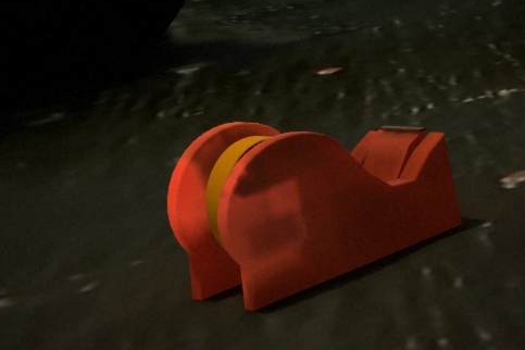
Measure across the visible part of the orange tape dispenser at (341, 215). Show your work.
True span: about 4.8 cm
Endpoints: (307, 131), (362, 266)
Apparent span = sqrt((362 - 307)^2 + (266 - 131)^2) = 146 px
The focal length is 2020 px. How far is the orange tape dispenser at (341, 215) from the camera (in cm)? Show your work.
Distance from the camera = focal length * true span / apparent span = 2020 * 4.8 / 146 = 66.4 cm
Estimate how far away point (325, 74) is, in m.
0.982
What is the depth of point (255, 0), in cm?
128.8
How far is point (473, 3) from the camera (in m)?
1.104
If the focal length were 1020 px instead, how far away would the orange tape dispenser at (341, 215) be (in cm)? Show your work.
Distance from the camera = focal length * true span / apparent span = 1020 * 4.8 / 146 = 33.5 cm
